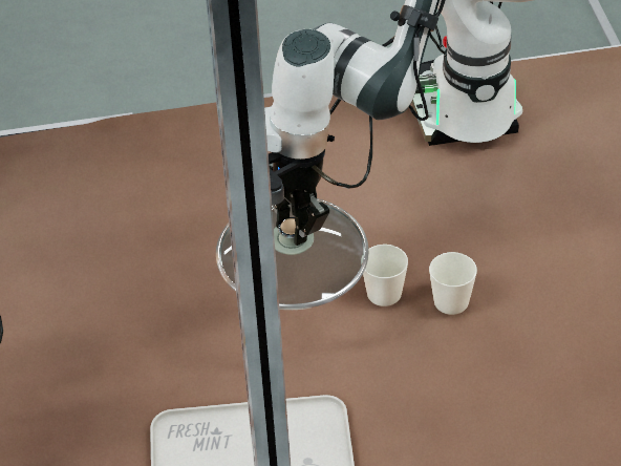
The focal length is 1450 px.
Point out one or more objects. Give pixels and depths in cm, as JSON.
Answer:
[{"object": "white cup", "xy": [391, 265], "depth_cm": 242.5}]

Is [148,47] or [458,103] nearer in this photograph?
[458,103]

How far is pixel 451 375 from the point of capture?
7.577ft

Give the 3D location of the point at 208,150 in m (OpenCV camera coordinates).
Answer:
(-0.191, -0.154, 2.710)

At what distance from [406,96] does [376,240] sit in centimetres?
49.5

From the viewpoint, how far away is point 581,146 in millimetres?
2683

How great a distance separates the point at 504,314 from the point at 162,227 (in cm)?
62.6

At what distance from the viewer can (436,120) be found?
2663mm

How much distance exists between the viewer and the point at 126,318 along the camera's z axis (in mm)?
2419

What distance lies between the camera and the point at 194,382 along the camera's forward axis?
2317 millimetres

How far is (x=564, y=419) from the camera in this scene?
2.24 meters

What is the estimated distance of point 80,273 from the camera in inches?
98.27

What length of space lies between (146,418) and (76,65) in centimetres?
203.0

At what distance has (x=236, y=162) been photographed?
132.4 cm

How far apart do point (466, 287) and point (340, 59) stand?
1.552 feet

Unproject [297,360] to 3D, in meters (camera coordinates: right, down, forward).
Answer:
(-0.021, 0.206, 2.342)

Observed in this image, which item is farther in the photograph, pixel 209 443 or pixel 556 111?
pixel 556 111

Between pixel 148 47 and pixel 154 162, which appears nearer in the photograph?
pixel 154 162
